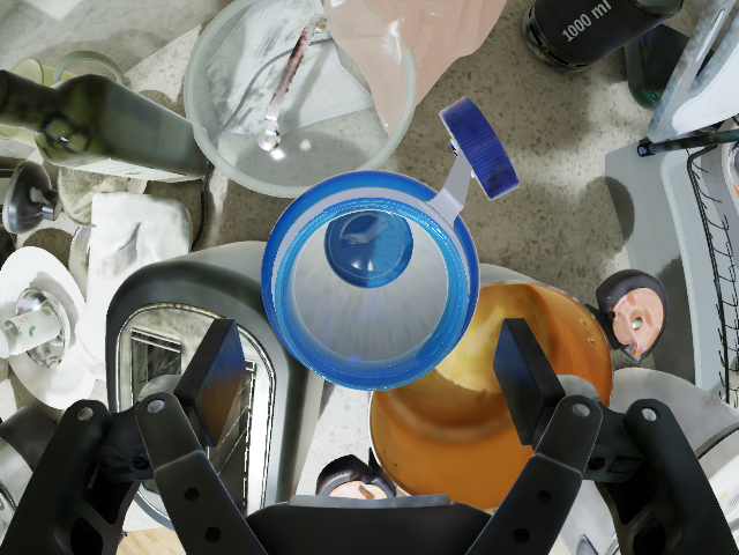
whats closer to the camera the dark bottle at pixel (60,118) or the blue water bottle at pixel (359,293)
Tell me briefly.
Looks like the dark bottle.
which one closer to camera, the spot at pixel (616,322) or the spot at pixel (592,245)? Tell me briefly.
The spot at pixel (616,322) sits closer.
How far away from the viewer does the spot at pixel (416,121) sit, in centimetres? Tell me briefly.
I'd estimate 37.5 cm.
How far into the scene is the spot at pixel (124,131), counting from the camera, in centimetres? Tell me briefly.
Approximately 21.8 cm.
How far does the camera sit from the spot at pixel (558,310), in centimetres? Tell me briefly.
Roughly 35.9 cm.
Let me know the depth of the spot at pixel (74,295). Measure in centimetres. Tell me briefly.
Roughly 36.4 cm from the viewpoint.
